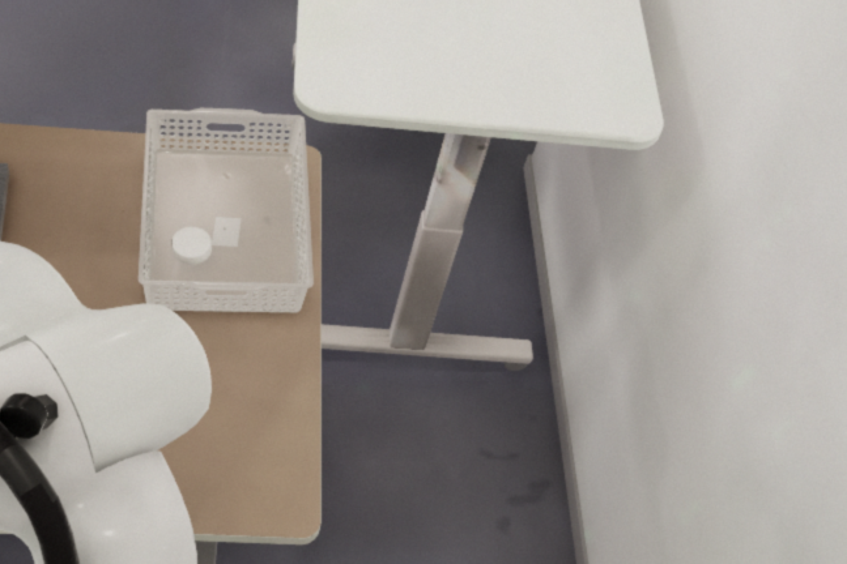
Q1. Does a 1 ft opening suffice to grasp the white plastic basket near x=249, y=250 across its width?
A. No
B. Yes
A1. B.

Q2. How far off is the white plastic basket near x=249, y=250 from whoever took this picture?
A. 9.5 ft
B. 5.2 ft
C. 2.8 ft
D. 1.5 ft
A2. B.

